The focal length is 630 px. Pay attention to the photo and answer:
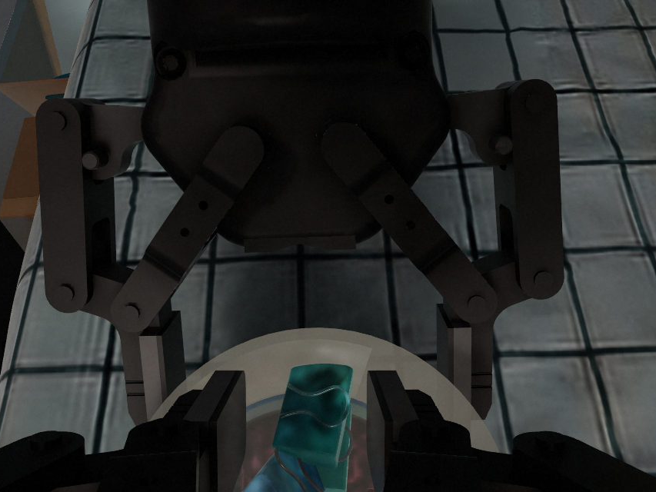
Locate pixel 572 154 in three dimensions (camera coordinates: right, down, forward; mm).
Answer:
(118, -44, 307)

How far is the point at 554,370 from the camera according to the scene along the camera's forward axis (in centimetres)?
25.0

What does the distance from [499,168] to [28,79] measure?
1021 millimetres

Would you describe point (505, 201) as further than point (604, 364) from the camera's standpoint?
No

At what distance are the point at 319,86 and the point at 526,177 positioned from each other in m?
0.060

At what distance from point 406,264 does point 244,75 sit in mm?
134

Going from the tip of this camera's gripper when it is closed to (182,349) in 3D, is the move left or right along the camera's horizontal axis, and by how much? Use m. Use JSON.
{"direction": "left", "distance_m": 0.042}

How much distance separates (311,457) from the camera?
0.192 m

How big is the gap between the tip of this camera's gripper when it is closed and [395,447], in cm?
3.8

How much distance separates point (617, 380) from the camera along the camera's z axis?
0.248 metres

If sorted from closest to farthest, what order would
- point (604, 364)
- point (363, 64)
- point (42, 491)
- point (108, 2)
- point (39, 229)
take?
point (42, 491)
point (363, 64)
point (604, 364)
point (39, 229)
point (108, 2)

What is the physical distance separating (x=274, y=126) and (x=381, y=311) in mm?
118

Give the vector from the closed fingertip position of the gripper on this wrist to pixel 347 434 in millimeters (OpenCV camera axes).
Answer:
(12, 21, 59)

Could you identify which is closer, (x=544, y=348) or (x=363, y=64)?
(x=363, y=64)

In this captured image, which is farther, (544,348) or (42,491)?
(544,348)

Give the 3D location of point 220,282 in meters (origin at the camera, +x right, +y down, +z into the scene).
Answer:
(-0.046, 0.016, 0.268)

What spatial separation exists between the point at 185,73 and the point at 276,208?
1.67 inches

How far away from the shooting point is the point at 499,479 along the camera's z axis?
0.339 ft

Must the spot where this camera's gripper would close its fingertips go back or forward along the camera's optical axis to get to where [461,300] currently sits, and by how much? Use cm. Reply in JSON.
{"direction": "forward", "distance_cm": 2.7}

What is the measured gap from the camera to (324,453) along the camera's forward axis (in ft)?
0.605

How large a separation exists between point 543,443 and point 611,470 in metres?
0.011

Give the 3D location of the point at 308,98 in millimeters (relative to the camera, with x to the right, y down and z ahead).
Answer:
(-5, -39, 165)

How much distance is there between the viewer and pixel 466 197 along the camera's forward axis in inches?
11.55

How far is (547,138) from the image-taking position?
166 millimetres

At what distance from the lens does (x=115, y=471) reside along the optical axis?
0.083 meters

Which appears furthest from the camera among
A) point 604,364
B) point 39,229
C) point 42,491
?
point 39,229

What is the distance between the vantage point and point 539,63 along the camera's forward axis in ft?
1.117
